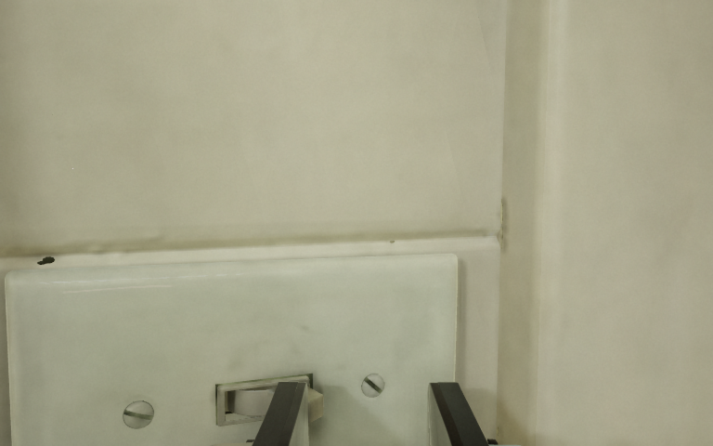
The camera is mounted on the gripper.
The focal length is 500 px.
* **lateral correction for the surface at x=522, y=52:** right
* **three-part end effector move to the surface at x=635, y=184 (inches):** 3 right, 2 up, 1 forward
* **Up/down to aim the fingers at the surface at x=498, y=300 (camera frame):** up
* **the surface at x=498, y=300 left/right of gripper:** right
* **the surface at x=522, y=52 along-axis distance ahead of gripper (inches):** 1
